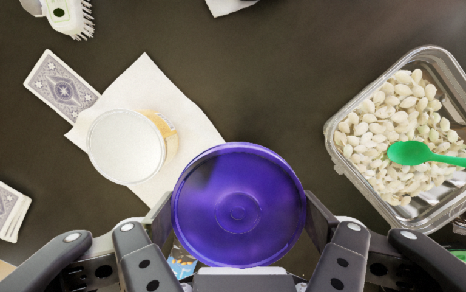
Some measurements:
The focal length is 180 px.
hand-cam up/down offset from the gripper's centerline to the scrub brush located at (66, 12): 171 mm up
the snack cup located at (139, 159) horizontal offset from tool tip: 108 mm left
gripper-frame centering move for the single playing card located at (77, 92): 215 mm left, then 87 mm up
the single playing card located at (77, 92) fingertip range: 266 mm
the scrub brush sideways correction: 190 mm left
